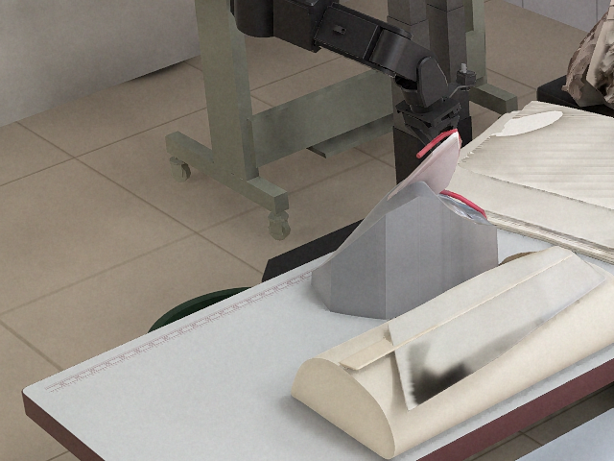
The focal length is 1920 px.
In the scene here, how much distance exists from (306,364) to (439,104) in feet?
2.195

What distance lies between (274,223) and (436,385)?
7.142ft

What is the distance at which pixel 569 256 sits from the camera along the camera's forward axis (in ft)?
9.381

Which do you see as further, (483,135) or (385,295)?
(483,135)

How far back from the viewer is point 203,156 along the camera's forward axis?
493.7cm

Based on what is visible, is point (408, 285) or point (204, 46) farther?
point (204, 46)

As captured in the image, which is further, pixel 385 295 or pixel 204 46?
pixel 204 46

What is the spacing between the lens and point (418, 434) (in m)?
2.637

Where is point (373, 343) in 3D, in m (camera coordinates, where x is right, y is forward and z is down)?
(0.094, 2.707, 0.159)

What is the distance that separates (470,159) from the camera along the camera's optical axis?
3375 millimetres

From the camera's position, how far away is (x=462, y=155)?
3402mm

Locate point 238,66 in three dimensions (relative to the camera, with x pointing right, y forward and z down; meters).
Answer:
(-0.166, 4.651, -0.397)

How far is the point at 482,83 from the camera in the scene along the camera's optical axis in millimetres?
5172

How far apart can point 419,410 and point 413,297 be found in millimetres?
375

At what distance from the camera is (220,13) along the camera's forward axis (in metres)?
4.606

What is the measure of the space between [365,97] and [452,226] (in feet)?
6.461

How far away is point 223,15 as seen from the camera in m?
4.598
